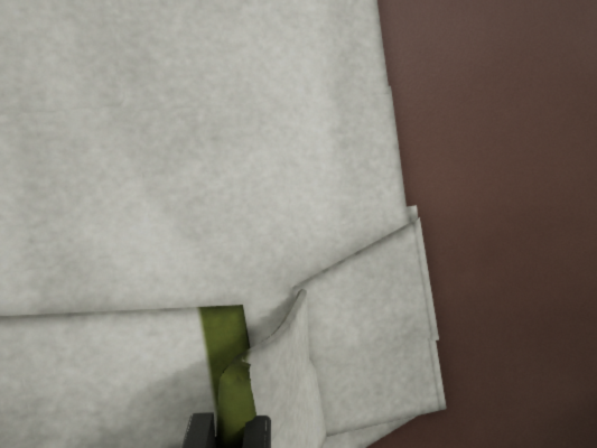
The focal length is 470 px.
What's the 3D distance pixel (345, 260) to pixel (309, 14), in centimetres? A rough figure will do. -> approximately 13 centimetres
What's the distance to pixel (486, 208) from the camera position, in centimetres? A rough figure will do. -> approximately 30 centimetres
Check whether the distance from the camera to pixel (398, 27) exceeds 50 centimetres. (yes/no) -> no
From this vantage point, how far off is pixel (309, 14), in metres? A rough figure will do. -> approximately 0.25 metres
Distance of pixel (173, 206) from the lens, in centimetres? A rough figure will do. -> approximately 23 centimetres
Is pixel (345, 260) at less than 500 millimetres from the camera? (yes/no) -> yes
